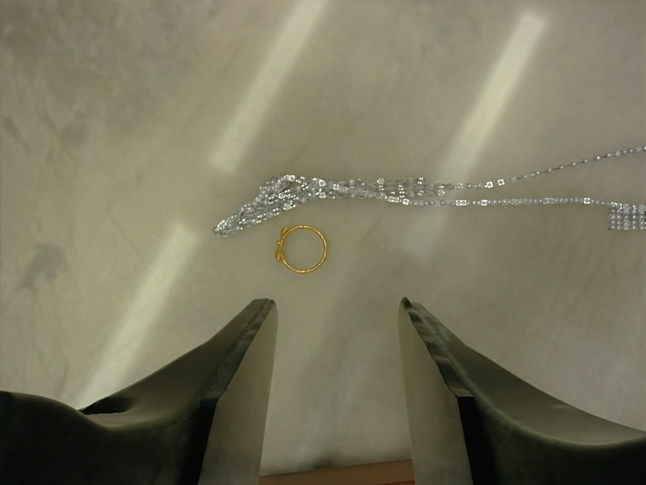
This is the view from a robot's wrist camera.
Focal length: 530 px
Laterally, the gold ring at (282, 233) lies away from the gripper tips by 2.2 centimeters to the left.
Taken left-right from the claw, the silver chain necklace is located 11.5 centimeters to the right.
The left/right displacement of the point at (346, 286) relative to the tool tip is 0.5 centimeters to the right.
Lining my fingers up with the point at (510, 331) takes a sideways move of 7.2 centimeters to the right.
